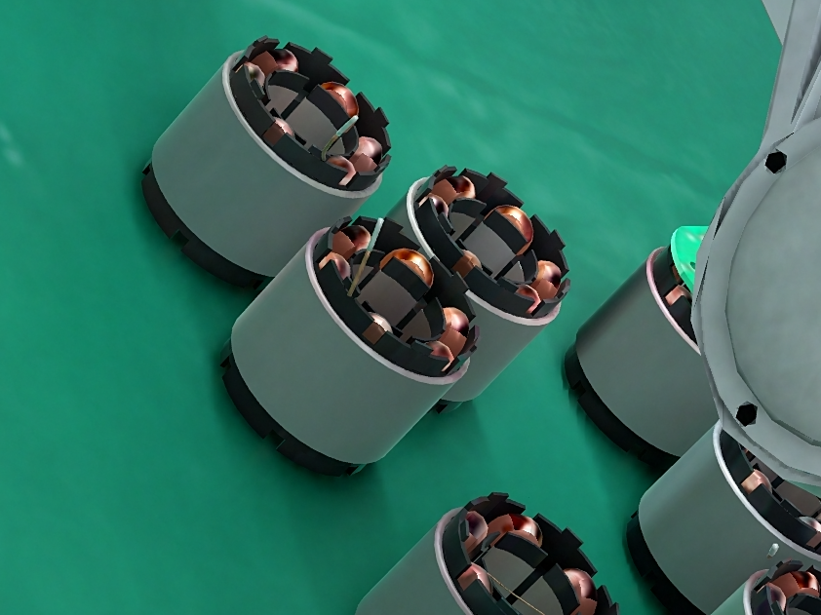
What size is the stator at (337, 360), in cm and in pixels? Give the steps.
Real size ~ 5.2 cm
Edges: (274, 430), (429, 260)
Apparent size = sqrt((429 - 274)**2 + (430 - 260)**2) = 230 px
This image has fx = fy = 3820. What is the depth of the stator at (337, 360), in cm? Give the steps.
Distance from the camera = focal length * real size / apparent size = 3820 * 5.2 / 230 = 86.4 cm
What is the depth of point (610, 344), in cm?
92.0
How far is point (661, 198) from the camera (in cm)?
103.6
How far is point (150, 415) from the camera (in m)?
0.805
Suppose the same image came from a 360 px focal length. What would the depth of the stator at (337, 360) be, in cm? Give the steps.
Distance from the camera = focal length * real size / apparent size = 360 * 5.2 / 230 = 8.1 cm
